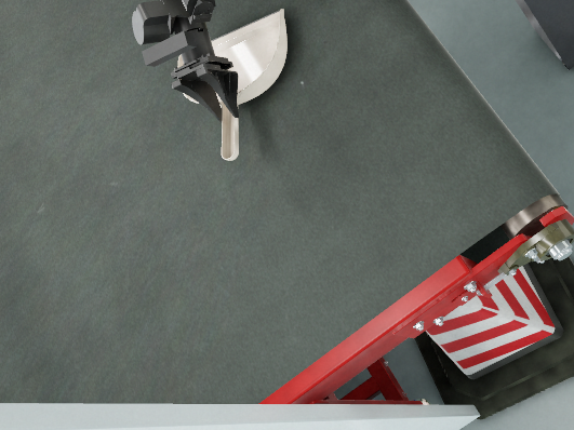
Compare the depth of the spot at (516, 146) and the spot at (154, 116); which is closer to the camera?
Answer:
spot at (516, 146)
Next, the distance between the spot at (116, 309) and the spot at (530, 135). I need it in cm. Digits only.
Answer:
112
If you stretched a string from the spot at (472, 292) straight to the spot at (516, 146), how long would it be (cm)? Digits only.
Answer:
25
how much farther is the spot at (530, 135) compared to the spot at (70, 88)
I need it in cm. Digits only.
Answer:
31
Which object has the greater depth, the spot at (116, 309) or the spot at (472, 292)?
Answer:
spot at (116, 309)
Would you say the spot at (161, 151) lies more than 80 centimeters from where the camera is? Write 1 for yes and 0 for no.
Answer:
1
